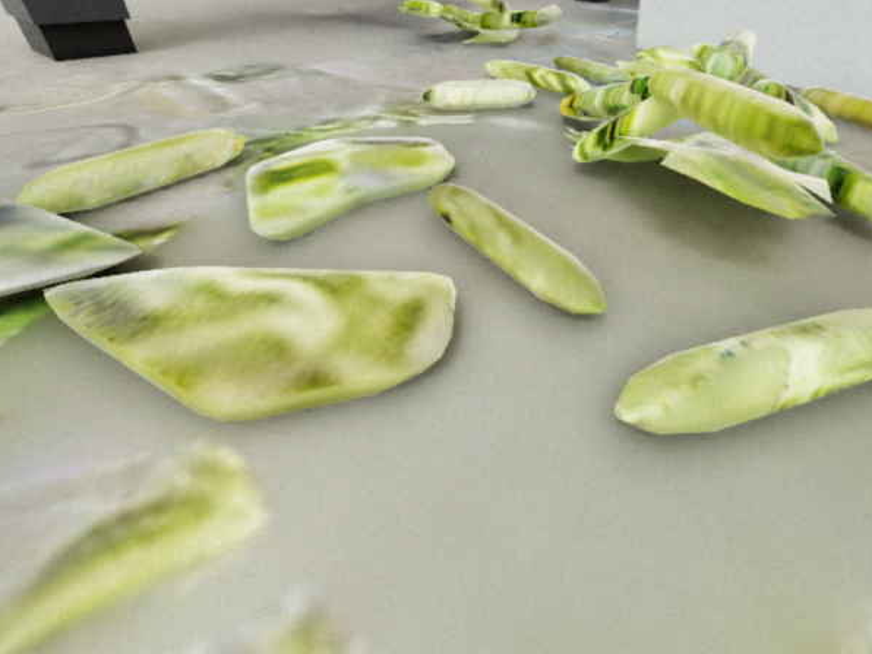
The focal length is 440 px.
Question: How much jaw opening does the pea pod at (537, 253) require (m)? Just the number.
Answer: 0.012

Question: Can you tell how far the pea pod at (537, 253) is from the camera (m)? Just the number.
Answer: 0.094

